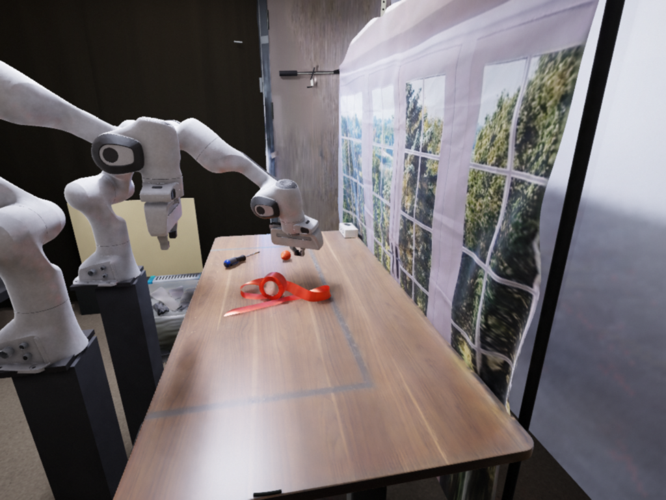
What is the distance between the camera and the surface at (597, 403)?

Around 143 cm

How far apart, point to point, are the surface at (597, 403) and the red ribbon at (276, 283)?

Around 134 cm

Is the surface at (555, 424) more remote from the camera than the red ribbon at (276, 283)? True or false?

True

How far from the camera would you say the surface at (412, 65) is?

Around 107 cm

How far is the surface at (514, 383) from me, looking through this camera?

Around 190 cm

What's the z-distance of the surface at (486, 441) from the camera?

Around 69 cm

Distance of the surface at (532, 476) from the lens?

Around 157 cm

